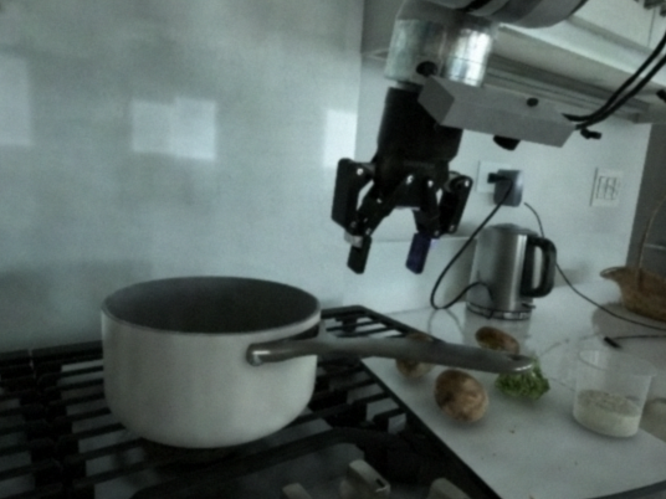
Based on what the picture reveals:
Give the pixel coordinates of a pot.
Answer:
(184,338)

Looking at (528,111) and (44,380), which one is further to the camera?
(44,380)

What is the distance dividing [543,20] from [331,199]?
57.4cm

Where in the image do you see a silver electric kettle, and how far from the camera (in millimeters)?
(493, 267), 1023 millimeters

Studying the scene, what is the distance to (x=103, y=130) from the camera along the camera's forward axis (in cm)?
65.6

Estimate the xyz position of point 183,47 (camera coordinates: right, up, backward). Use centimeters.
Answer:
(-20.7, 27.9, -69.5)

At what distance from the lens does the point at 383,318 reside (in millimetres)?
821

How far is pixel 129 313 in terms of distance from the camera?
500 millimetres

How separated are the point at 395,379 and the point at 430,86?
1.111 feet

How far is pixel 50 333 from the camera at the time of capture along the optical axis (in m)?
0.660

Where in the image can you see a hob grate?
(51,363)

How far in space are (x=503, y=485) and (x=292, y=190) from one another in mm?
575

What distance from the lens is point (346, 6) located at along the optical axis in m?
0.833

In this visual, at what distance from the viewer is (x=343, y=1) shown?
0.828 m

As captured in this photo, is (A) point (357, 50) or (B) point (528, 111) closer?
(B) point (528, 111)

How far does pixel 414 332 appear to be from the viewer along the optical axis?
761 mm

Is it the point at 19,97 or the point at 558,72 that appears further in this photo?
the point at 558,72

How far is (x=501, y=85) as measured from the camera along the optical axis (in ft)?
3.633

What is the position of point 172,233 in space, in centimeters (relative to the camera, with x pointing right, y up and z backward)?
(-23.6, 2.2, -73.0)

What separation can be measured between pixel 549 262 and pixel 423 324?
0.922 ft

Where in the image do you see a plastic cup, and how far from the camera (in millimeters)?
(603, 406), 463 millimeters
